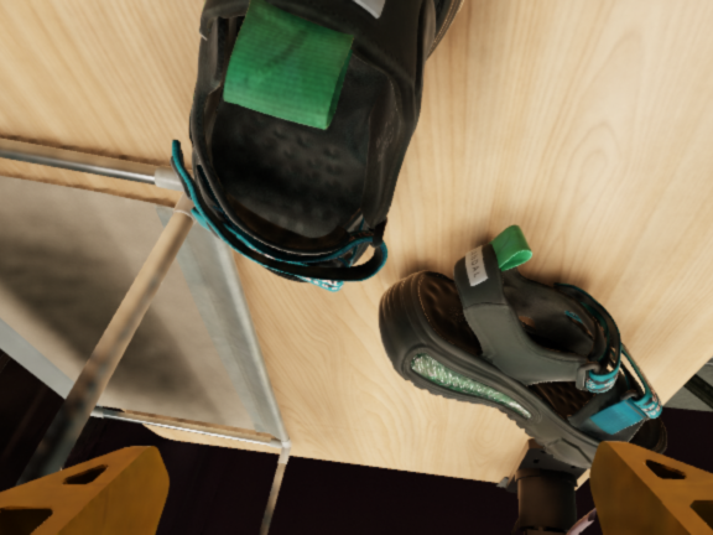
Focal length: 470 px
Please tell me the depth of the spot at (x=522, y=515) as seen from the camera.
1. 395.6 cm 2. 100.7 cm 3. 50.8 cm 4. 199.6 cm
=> 3
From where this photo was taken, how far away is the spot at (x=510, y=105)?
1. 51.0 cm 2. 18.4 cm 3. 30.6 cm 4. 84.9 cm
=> 2
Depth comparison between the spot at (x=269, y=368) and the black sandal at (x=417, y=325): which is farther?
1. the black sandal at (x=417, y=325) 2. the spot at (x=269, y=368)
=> 2
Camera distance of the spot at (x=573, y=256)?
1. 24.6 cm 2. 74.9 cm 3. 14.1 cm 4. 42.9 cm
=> 1
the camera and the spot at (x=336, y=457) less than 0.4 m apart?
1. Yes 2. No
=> 2
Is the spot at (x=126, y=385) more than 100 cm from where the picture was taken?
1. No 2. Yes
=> 1
